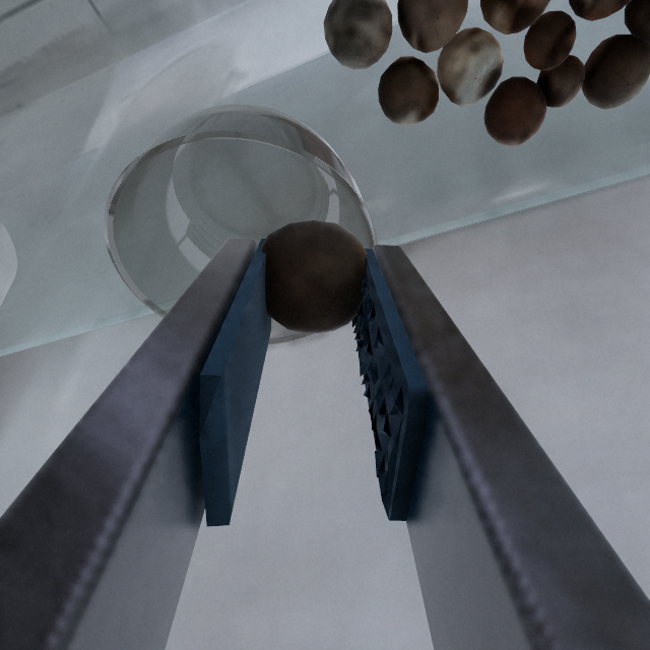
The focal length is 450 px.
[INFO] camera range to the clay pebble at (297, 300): 0.081 metres
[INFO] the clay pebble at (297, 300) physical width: 0.017 metres
